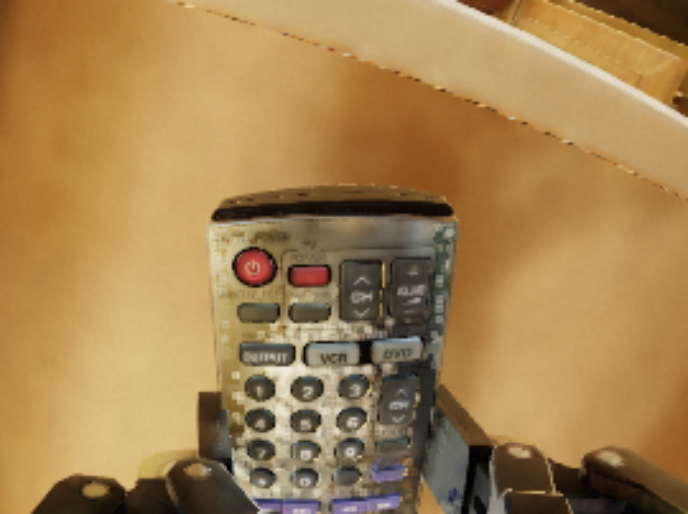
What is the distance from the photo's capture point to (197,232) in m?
0.201

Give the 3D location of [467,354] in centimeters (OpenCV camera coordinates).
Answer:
(4.5, 3.4, 24.0)

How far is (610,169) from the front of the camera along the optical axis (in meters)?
0.212

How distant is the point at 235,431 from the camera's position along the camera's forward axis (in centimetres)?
15.1

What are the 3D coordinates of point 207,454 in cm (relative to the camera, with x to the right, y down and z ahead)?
(-2.6, 3.8, 12.6)

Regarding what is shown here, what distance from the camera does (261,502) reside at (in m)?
0.160

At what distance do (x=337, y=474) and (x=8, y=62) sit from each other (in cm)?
13.9

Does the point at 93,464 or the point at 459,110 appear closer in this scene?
the point at 459,110

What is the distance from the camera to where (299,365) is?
0.471 ft

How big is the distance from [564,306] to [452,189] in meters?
0.066

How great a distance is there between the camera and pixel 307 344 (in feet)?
0.467

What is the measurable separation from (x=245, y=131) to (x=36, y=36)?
6.4cm

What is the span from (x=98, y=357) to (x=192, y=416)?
0.041 meters

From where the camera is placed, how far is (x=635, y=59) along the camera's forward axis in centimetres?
25.2

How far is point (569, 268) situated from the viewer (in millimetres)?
228

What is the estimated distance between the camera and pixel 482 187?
208 millimetres

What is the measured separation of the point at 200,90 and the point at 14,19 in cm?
5.5

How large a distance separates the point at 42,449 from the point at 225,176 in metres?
0.131

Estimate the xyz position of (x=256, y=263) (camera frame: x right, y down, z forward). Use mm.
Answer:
(-17, 1, 131)
